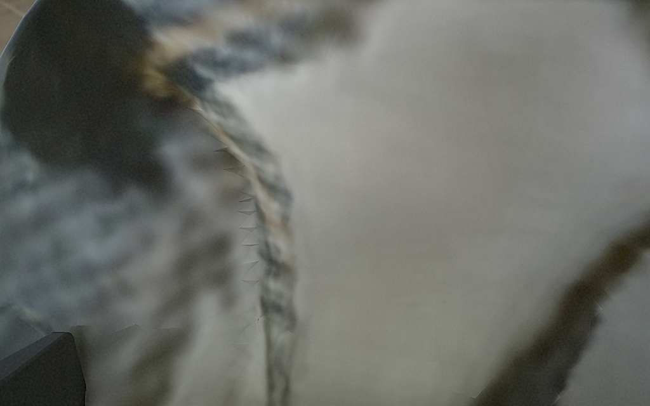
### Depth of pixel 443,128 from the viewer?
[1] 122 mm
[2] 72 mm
[2] 72 mm

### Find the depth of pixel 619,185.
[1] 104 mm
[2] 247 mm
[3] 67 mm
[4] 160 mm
[3] 67 mm

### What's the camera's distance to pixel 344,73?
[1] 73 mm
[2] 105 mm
[1] 73 mm

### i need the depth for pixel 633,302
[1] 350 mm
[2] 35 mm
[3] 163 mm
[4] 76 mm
[4] 76 mm

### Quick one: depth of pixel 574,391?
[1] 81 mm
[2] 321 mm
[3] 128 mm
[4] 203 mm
[1] 81 mm

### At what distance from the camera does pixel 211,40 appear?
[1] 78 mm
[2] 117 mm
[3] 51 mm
[1] 78 mm

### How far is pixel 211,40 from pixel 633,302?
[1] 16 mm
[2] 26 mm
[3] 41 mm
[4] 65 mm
[4] 65 mm

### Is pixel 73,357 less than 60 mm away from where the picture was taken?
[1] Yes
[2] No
[2] No

